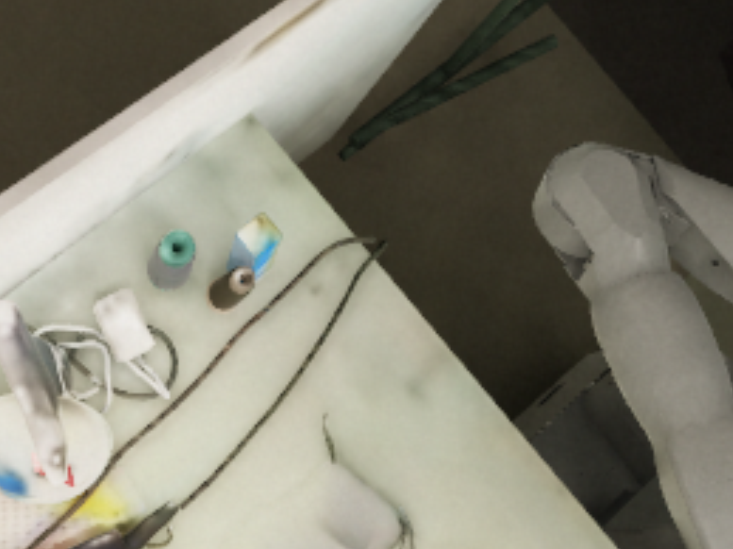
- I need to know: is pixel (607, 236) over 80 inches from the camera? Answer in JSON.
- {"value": false}
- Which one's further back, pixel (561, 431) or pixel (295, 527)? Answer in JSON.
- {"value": "pixel (561, 431)"}
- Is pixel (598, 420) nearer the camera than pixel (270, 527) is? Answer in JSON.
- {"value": false}
